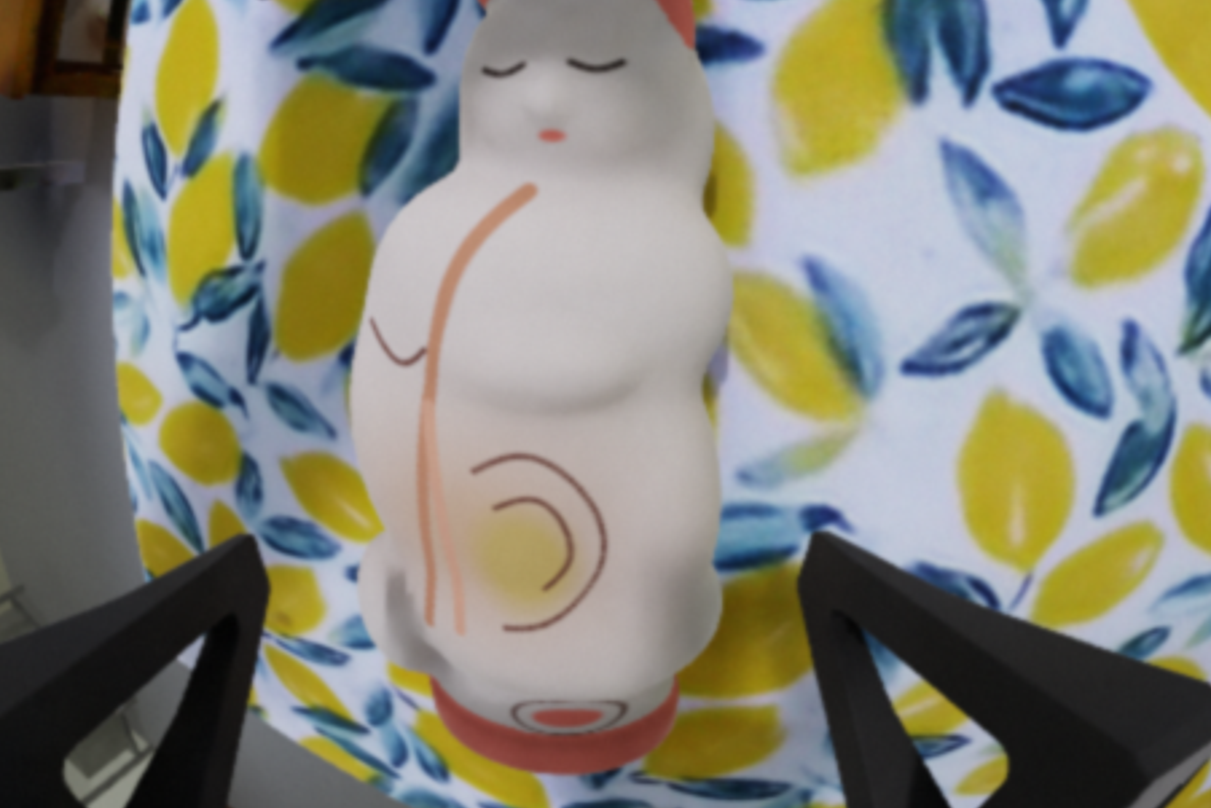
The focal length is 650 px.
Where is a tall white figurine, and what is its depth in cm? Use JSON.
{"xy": [535, 291], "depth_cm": 12.3}
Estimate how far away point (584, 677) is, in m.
0.136
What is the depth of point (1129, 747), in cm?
3.1
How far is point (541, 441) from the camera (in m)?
0.128
